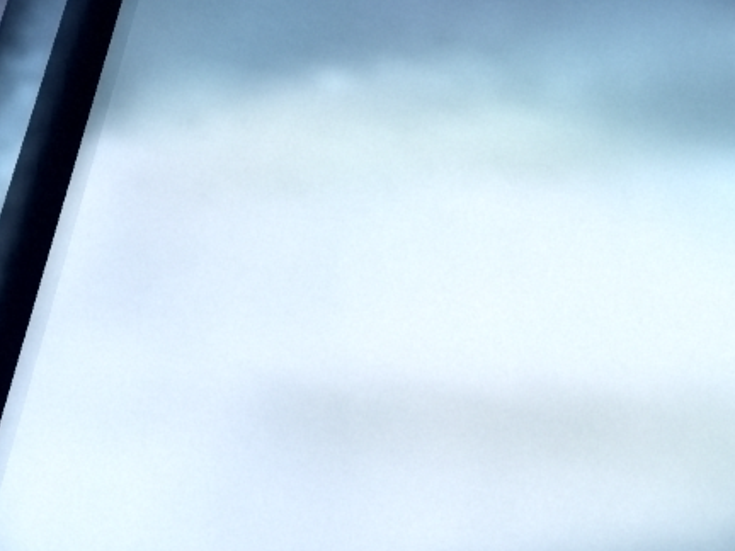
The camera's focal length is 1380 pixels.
distance camera point <164, 354>
Round it.
19 centimetres
distance camera point <693, 381>
Round it.
20 centimetres
distance camera point <169, 286>
Round it.
20 centimetres
distance camera point <162, 257>
Round it.
20 centimetres
distance camera point <698, 92>
Round it.
22 centimetres
distance camera point <708, 451>
Round it.
20 centimetres
What's the range from the camera to point <502, 193>? Round it.
21 centimetres
How far are point <169, 286> and point <693, 381> from each other? Round it.
8 centimetres
